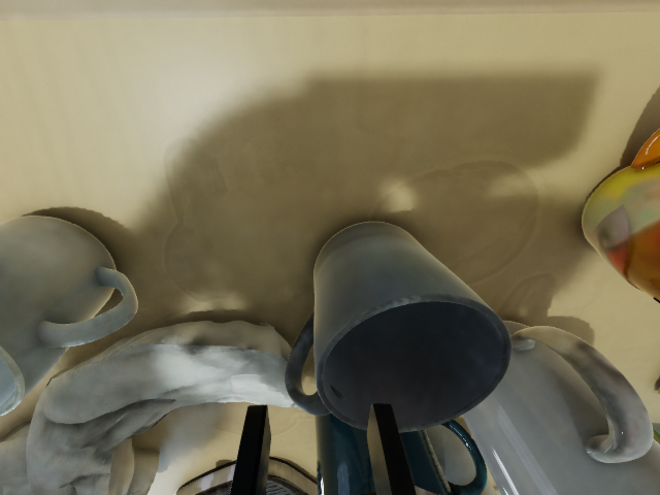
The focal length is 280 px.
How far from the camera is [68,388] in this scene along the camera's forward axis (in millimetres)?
183

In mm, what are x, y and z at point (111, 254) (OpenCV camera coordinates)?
(-147, 5, 176)

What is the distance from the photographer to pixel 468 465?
0.862 ft

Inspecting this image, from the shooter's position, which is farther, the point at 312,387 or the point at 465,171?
the point at 312,387

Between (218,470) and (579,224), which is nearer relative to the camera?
(579,224)

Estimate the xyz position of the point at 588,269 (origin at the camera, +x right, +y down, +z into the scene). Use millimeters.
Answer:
(194, 17, 228)

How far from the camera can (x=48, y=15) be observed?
4.66 inches

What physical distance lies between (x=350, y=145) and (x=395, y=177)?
0.115 feet

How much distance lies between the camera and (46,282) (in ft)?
0.418

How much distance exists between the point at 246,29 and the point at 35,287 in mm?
159

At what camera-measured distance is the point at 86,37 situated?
124 millimetres

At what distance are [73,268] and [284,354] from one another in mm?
132

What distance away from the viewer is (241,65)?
0.452 ft

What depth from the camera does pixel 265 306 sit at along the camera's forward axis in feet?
0.690

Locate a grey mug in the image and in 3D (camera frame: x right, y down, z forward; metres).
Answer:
(370,314), at (0.015, 0.025, 0.108)

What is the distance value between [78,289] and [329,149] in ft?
0.528

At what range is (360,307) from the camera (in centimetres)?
11.2

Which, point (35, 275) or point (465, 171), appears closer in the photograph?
point (35, 275)
